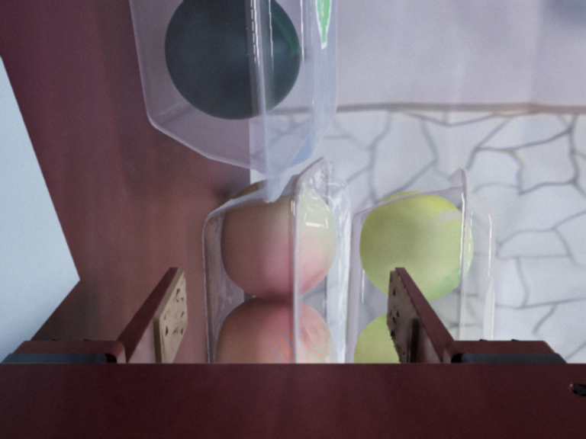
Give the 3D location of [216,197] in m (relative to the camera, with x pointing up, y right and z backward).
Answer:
(0.014, -0.048, -0.340)

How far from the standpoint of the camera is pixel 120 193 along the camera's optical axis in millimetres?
226

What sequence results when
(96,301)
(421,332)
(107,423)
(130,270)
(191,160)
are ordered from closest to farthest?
1. (107,423)
2. (421,332)
3. (96,301)
4. (130,270)
5. (191,160)

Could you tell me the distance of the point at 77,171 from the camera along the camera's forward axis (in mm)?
195

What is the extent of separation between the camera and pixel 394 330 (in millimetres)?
190

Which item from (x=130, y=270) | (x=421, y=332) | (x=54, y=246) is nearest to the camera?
(x=421, y=332)

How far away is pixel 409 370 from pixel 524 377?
0.078 feet

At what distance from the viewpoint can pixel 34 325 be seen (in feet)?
0.57

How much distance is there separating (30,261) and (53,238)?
0.01m

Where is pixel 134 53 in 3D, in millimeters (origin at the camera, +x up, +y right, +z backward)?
(71, -67, -231)

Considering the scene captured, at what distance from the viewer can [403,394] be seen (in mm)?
109

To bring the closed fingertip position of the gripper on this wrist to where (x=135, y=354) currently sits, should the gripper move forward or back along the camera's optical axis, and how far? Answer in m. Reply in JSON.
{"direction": "back", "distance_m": 0.058}

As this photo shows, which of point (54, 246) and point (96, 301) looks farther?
point (96, 301)

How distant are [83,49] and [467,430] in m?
0.17

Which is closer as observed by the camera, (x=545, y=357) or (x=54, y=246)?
(x=545, y=357)

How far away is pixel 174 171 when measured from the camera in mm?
276

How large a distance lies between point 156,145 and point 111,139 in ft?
0.13

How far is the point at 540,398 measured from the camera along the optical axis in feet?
0.35

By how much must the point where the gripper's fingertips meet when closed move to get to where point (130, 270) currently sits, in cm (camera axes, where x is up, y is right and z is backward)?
(0.7, -6.9, -3.3)

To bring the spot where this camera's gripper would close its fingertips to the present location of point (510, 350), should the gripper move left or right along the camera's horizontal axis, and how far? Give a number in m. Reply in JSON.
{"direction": "right", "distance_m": 0.054}

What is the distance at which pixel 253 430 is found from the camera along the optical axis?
0.10 meters

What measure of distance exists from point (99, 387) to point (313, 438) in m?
0.05

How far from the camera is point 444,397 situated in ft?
0.35

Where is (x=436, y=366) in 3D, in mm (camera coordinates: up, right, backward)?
(-32, 31, -119)

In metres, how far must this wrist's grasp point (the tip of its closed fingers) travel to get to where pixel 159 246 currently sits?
0.09

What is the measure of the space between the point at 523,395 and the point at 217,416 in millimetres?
60

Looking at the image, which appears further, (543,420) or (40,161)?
(40,161)
